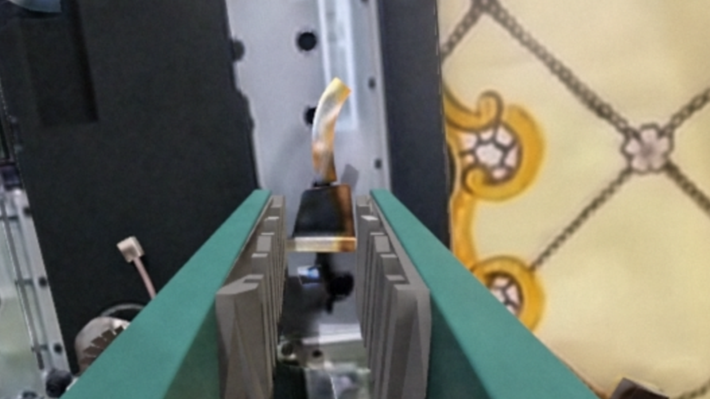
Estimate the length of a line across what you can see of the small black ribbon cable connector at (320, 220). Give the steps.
Real span: about 1.5 cm
Opposite edges: (320, 187), (320, 251)
Span in the image = 251 - 187 = 64 px
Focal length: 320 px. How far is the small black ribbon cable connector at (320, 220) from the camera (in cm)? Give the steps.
Depth = focal length * real span / span in the image = 320 * 1.5 / 64 = 7.5 cm
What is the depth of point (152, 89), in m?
0.09
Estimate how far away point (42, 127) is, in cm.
9.3
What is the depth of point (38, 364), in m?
0.10
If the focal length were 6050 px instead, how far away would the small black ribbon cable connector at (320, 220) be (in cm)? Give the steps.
Depth = focal length * real span / span in the image = 6050 * 1.5 / 64 = 141.8 cm
